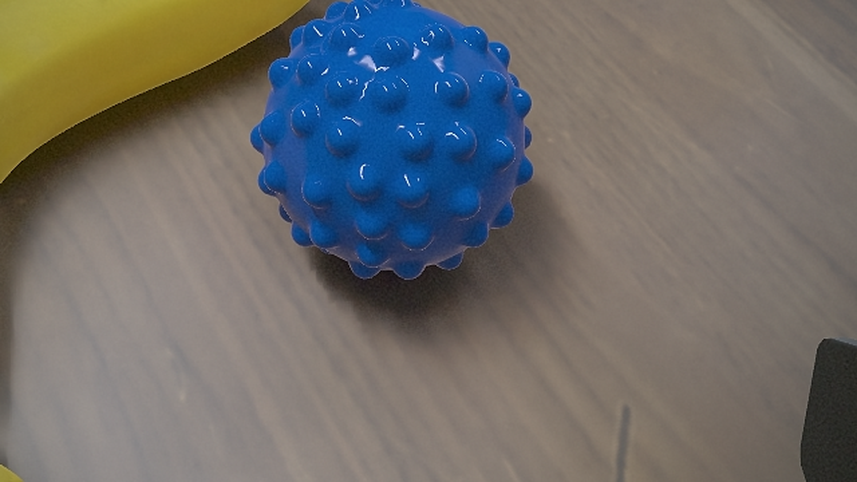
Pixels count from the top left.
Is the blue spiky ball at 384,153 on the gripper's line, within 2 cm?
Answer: yes
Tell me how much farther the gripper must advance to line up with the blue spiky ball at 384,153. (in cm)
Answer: Still 9.9 cm.
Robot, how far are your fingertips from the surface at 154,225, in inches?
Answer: About 6.2 in straight-line.
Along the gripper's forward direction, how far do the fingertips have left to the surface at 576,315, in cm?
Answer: 12.1 cm forward.
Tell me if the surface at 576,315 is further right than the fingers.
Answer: yes
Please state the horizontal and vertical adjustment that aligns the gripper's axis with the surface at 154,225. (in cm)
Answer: Move 6.3 cm left and 3.8 cm down.
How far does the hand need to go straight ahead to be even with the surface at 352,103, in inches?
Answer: Roughly 4.1 in ahead of the tips.
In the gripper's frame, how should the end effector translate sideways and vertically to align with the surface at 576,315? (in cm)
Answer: You'd move 3.8 cm right and 5.3 cm down.
